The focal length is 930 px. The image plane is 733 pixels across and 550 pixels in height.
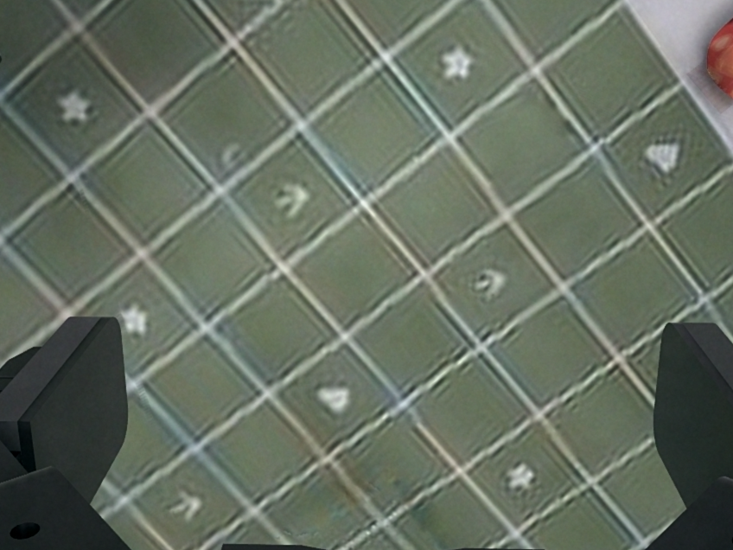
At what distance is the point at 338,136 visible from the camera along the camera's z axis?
1.413 feet

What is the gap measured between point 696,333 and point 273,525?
1.282ft

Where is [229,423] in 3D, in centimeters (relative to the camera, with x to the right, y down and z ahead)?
(-7.0, 7.5, 47.6)

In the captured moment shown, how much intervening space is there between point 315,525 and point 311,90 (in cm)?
22.8

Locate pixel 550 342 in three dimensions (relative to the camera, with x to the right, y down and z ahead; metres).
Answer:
(0.091, 0.033, 0.465)

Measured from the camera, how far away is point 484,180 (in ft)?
1.44

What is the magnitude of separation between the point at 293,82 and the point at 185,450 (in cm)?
19.5

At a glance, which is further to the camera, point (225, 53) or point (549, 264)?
point (549, 264)

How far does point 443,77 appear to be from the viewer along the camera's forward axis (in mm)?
423

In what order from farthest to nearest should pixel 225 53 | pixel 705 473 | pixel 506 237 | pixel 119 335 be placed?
1. pixel 506 237
2. pixel 225 53
3. pixel 119 335
4. pixel 705 473

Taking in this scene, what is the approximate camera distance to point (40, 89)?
0.42m

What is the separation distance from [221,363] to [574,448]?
18.6cm

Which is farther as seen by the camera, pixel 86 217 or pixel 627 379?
pixel 627 379

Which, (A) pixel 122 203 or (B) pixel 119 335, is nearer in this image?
(B) pixel 119 335

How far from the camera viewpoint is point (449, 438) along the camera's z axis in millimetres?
481

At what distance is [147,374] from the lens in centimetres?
46.7

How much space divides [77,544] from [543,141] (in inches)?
14.92

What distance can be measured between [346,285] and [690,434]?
12.87 inches

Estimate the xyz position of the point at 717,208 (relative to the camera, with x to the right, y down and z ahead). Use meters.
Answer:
(0.167, -0.032, 0.445)

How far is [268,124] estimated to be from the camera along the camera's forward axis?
42.8cm

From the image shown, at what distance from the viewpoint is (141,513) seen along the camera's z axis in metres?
0.49

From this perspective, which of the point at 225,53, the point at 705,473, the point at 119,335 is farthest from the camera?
the point at 225,53

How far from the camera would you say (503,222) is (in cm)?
44.5
